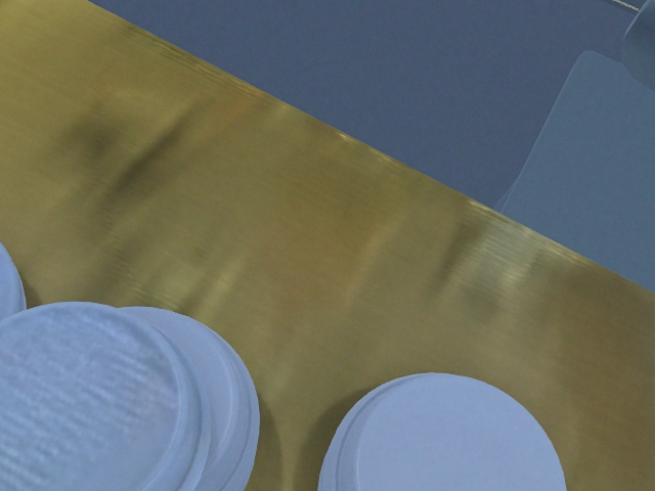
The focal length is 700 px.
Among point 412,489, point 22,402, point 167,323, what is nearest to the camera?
point 22,402

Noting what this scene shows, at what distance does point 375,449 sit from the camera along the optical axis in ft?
0.74

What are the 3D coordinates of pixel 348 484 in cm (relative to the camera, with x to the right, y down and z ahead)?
(0.7, 7.6, 22.4)

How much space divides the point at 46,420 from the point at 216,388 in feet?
0.18

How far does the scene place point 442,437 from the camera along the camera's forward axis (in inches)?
9.14

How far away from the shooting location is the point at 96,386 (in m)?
0.21

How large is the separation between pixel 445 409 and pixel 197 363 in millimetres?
85

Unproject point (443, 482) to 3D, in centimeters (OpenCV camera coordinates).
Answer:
(3.7, 7.5, 22.4)

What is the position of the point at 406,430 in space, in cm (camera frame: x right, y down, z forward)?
(2.6, 6.1, 23.2)

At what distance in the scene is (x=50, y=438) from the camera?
195mm

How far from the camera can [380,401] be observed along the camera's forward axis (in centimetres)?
23.6

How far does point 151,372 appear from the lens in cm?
21.1

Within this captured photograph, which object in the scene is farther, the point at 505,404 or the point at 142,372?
the point at 505,404

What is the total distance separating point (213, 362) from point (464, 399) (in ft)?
0.28

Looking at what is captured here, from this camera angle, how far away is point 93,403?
0.20 meters

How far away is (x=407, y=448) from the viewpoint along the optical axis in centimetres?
22.9

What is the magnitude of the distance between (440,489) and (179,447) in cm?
8.3

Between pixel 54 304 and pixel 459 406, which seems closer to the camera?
pixel 54 304

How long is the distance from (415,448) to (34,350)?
12.2 centimetres

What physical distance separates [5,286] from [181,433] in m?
0.10

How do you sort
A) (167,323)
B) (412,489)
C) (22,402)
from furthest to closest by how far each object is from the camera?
1. (167,323)
2. (412,489)
3. (22,402)

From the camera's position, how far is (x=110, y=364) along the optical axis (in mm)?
210
